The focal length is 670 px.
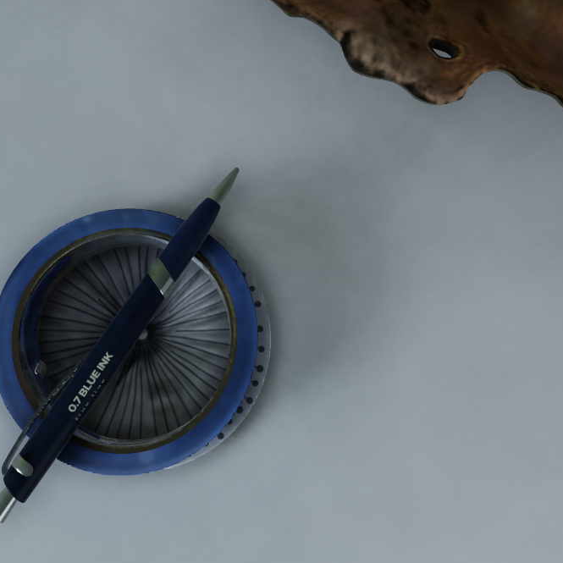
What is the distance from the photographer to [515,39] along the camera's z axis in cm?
27.4

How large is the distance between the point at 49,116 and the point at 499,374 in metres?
0.219

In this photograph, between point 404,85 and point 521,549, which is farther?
point 521,549

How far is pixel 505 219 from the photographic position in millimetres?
295

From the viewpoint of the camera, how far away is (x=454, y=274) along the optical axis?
28.8 centimetres

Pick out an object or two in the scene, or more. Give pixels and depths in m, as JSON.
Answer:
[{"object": "blue pen", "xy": [33, 458], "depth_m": 0.214}, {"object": "blue tape roll", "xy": [123, 229], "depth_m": 0.241}]

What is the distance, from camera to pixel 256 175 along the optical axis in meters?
0.285

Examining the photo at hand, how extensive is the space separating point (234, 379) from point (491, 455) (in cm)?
11.5

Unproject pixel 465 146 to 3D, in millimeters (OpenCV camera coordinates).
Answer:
(81, -60, 298)

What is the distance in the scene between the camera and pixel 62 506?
0.254 meters

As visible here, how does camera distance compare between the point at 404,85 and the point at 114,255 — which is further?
the point at 114,255

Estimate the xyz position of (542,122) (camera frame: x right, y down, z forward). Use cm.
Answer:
(11.6, -7.1, 30.4)

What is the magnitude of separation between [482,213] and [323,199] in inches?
2.72

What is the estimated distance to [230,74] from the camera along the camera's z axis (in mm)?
291

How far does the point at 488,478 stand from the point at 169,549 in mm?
130

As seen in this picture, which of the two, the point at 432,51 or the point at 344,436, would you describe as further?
the point at 344,436

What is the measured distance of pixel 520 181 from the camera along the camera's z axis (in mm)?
298

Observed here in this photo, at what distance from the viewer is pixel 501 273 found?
0.953 feet
